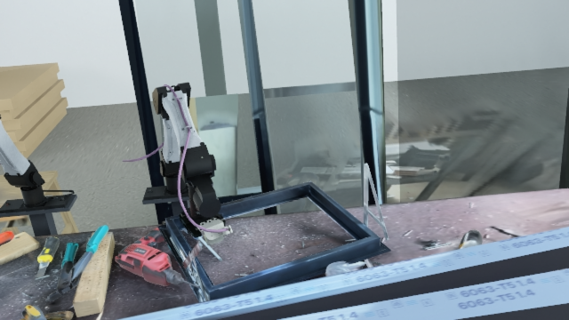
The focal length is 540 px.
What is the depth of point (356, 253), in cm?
139.8
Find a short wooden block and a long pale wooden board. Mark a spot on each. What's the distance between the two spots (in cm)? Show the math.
Short wooden block: pixel (6, 252), depth ≈ 151.1 cm
Long pale wooden board: pixel (92, 281), depth ≈ 131.8 cm
Difference in the image plane ≈ 31.1 cm
Depth difference = 151.1 − 131.8 = 19.3 cm
Straight-line distance = √(difference in the image plane² + depth difference²) = √(31.1² + 19.3²) = 36.6 cm
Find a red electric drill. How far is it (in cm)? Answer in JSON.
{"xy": [132, 259], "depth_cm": 138.4}
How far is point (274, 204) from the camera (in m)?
1.650
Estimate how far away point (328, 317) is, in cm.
110.4
